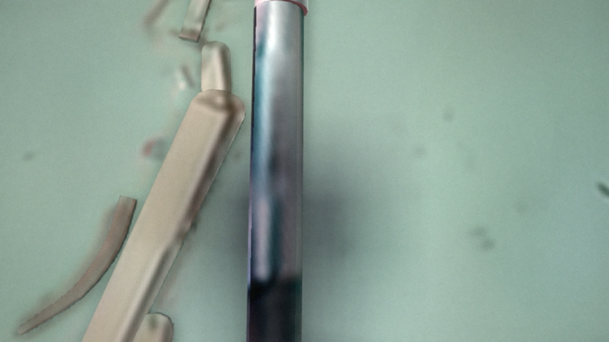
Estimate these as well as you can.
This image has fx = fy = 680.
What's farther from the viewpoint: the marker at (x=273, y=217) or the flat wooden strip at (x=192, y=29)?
The flat wooden strip
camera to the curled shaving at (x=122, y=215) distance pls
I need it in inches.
6.6 in
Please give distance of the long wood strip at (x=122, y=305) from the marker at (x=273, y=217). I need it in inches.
2.7 in
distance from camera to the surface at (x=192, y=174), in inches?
6.7 in
